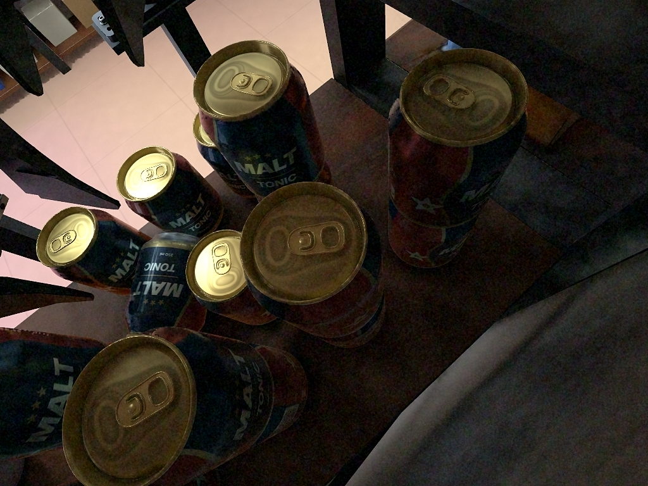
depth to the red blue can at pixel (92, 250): 10.6 in.
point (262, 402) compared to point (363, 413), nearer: Point (262, 402).
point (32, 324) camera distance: 14.0 in.
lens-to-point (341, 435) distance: 10.6 in.
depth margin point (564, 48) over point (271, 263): 1.5 in.
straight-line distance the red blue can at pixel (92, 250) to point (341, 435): 9.8 in.
